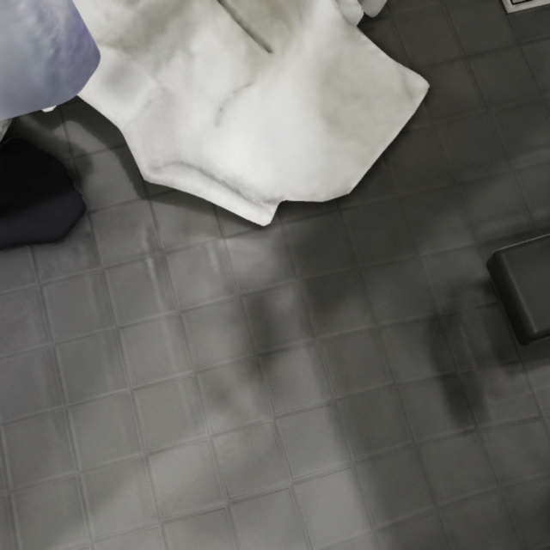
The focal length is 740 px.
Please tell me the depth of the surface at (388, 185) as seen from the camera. approx. 62.1cm
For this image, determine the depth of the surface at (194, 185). approx. 56.8cm
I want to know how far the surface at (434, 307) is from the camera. approx. 59.4cm
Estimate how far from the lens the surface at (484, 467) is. approx. 56.0cm
